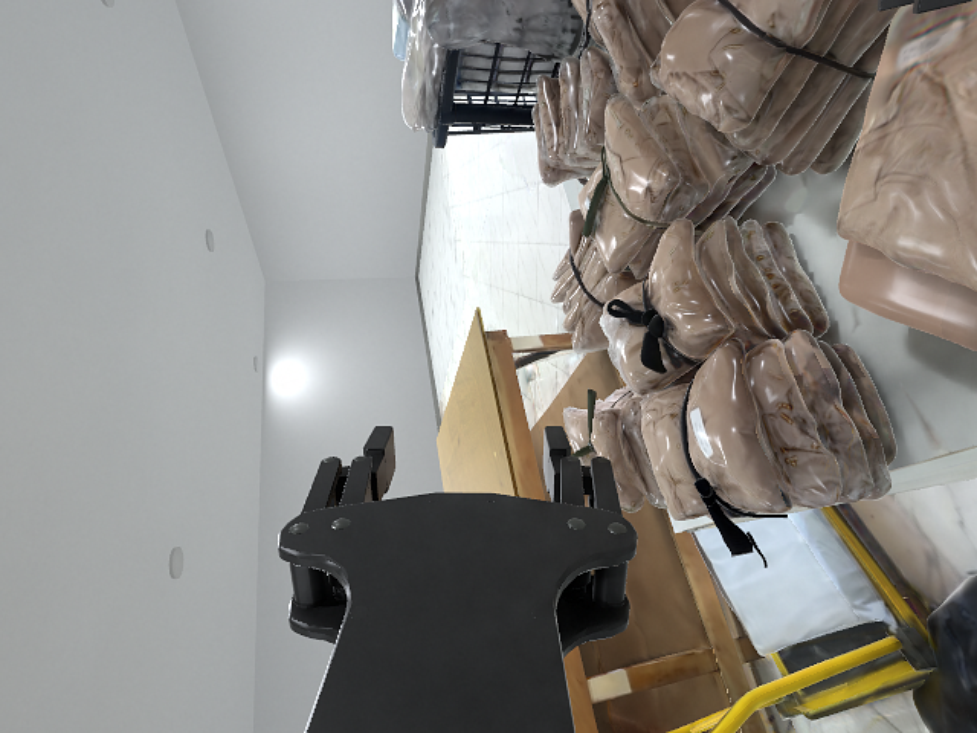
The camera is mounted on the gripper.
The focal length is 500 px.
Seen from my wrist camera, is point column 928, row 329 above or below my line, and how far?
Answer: Up by 1.7 cm
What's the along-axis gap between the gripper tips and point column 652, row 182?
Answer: 34.5 cm
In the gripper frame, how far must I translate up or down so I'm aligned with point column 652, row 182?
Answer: Up by 11.4 cm
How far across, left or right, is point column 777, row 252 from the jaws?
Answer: Right by 29.6 cm
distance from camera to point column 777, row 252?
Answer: 49.4 cm
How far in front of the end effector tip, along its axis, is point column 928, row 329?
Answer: 13.0 cm
